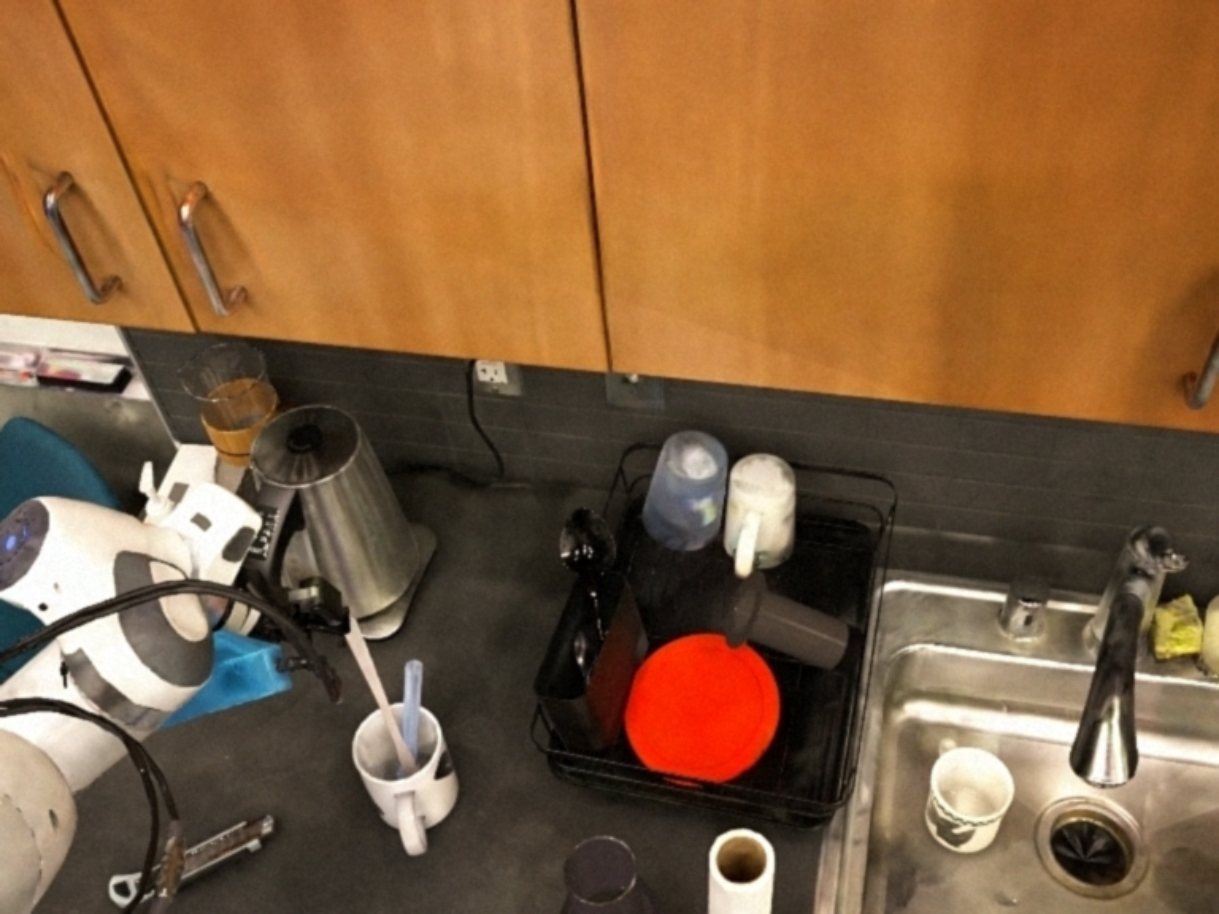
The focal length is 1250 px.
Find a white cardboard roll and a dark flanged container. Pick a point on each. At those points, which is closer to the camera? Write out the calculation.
White cardboard roll: pixel (746, 865), depth ≈ 104.8 cm
Dark flanged container: pixel (818, 633), depth ≈ 124.4 cm
Compare the depths: 104.8 < 124.4
Closer to the camera: white cardboard roll
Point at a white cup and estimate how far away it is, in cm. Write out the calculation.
Pixel: (751, 513)
Edge pixels: (725, 516), (795, 516)
Span in pixels = 795 − 725 = 70 px
Actual span ≈ 7.5 cm
Depth = focal length × actual span ÷ span in pixels = 1250 × 7.5 ÷ 70 = 133.9 cm
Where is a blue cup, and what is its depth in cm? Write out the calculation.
Pixel: (696, 476)
Edge pixels: (652, 480), (723, 500)
Span in pixels = √((723 − 652)² + (500 − 480)²) = 74 px
Actual span ≈ 8.0 cm
Depth = focal length × actual span ÷ span in pixels = 1250 × 8.0 ÷ 74 = 135.1 cm
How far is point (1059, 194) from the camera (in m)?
0.751
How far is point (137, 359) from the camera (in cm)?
154.1
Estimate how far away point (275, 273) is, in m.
0.946
